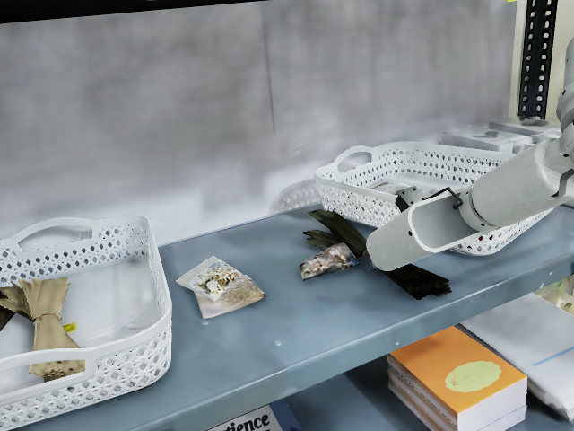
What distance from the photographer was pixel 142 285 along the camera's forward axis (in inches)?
25.70

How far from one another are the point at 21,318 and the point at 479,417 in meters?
0.71

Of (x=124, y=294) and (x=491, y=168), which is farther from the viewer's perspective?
(x=491, y=168)

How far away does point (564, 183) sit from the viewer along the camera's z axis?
0.37m

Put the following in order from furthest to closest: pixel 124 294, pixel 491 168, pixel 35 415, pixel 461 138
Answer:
pixel 461 138 → pixel 491 168 → pixel 124 294 → pixel 35 415

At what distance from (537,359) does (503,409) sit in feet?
0.58

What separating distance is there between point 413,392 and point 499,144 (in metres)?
0.46

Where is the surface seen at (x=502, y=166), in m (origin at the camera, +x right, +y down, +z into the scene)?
(0.182, -0.041, 0.410)

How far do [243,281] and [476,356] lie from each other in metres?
0.52

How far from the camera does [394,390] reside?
944 millimetres

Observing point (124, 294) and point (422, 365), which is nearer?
point (124, 294)

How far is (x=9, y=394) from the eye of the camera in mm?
405

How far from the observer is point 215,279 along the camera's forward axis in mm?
624

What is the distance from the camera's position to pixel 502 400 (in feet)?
2.69

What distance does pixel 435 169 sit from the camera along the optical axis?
91.3 centimetres

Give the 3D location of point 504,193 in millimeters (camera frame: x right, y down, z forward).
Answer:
(180, -18, 402)

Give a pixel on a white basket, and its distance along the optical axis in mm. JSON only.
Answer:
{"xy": [340, 194], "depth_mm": 772}

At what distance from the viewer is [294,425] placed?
0.82 metres
